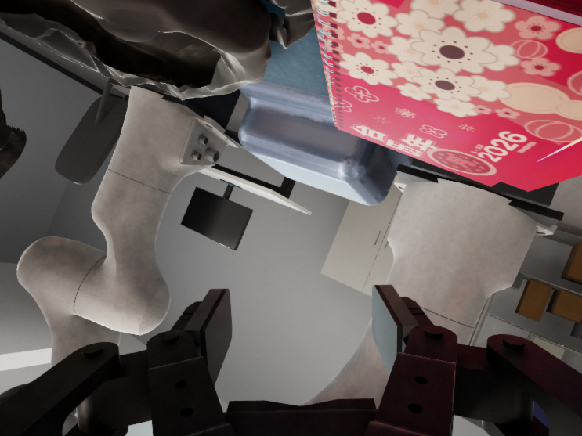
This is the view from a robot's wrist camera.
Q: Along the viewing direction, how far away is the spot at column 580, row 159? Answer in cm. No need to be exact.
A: About 23 cm
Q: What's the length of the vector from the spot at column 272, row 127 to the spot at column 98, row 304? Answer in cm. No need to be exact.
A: About 39 cm
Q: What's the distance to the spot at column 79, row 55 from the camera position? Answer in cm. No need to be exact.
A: About 38 cm
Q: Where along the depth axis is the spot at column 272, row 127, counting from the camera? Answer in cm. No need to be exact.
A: About 56 cm
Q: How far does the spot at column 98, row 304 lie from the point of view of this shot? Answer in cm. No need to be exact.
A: About 60 cm
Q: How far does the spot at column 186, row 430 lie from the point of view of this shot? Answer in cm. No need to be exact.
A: About 7 cm
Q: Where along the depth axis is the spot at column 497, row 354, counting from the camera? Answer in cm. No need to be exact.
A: About 9 cm
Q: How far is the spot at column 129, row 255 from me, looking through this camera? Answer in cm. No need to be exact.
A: About 62 cm
